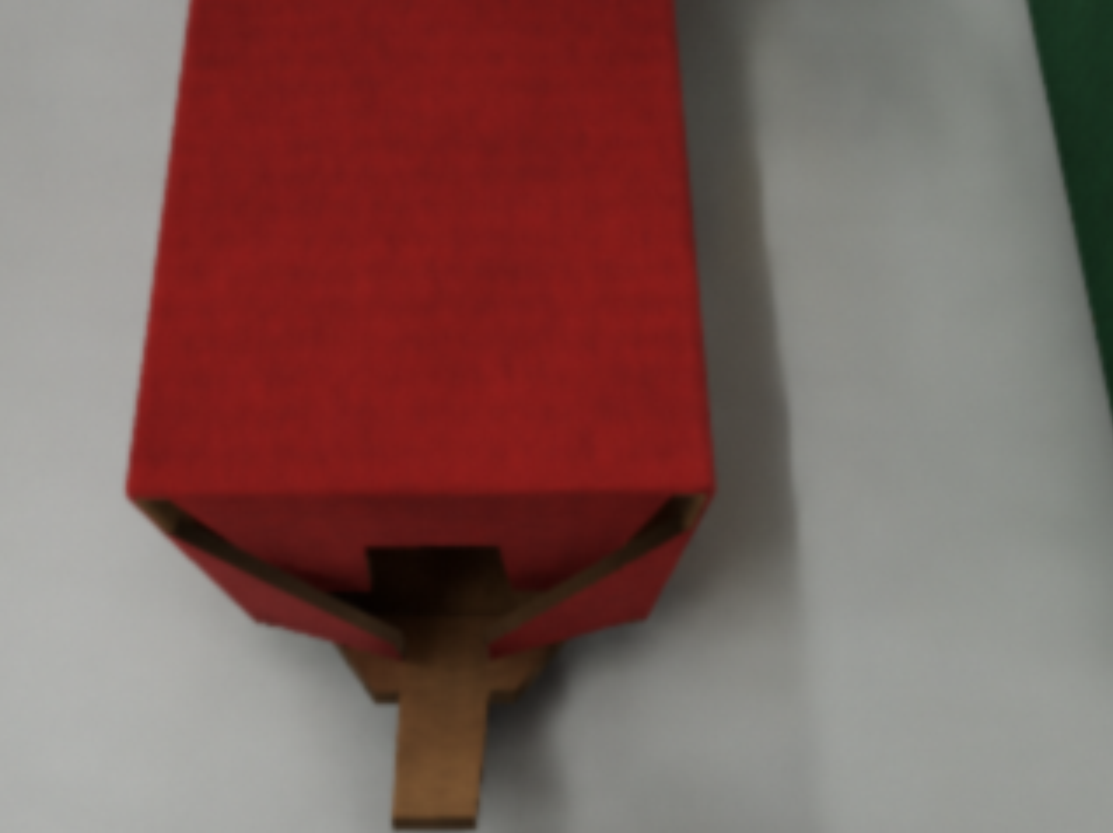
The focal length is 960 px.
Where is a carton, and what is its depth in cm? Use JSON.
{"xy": [484, 197], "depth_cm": 12.6}
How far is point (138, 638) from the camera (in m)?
0.175
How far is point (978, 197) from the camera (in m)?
0.206
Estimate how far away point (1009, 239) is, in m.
0.202
